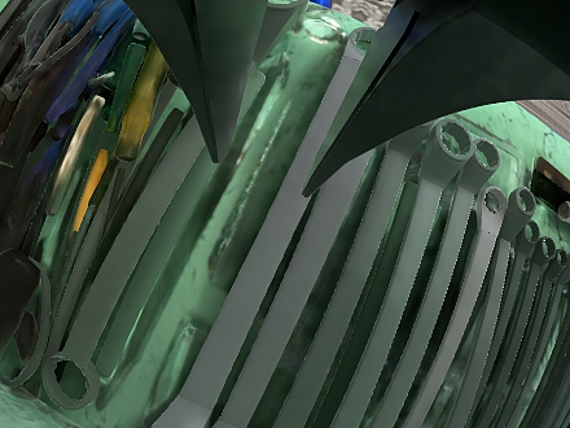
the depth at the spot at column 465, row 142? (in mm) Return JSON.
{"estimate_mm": 229}
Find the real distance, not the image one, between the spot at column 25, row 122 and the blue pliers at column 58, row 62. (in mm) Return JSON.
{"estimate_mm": 44}
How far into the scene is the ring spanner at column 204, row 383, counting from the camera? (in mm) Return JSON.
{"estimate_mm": 193}
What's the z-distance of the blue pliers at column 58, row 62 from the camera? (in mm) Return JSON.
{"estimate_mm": 174}
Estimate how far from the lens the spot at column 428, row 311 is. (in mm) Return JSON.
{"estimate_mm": 208}
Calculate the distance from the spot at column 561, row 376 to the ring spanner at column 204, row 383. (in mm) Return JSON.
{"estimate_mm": 284}
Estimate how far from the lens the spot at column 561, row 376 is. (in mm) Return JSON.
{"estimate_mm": 204}
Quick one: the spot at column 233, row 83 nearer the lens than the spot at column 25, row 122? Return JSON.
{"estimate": true}
